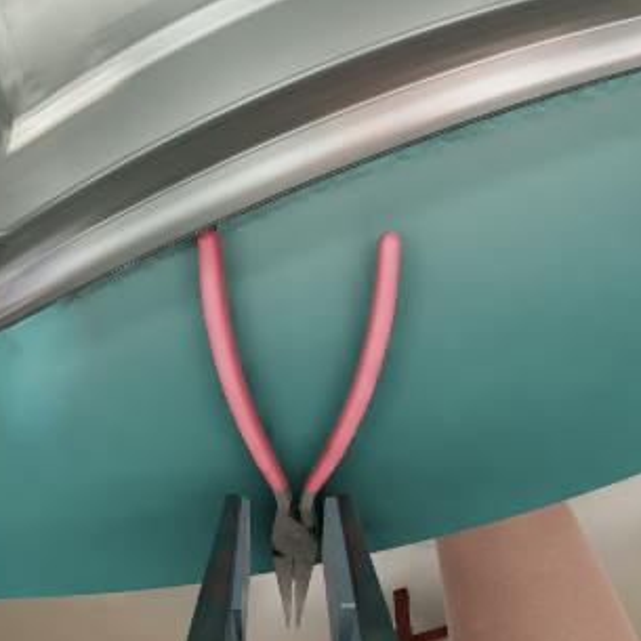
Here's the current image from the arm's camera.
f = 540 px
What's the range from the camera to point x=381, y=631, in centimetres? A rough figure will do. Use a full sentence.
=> From where the picture was taken, point x=381, y=631 is about 9 cm away.
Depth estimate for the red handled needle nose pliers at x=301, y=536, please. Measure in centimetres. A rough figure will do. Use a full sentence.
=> The depth of the red handled needle nose pliers at x=301, y=536 is 15 cm.
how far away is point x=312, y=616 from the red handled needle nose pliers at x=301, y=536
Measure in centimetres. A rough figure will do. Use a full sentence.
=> The segment joining the red handled needle nose pliers at x=301, y=536 and point x=312, y=616 has a length of 109 cm.
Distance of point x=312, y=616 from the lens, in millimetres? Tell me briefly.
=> Measured from the camera, point x=312, y=616 is 1060 mm away.
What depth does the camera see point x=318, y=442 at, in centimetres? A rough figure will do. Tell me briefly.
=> Point x=318, y=442 appears at a camera distance of 15 cm.
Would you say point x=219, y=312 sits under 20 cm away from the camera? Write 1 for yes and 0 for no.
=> 1
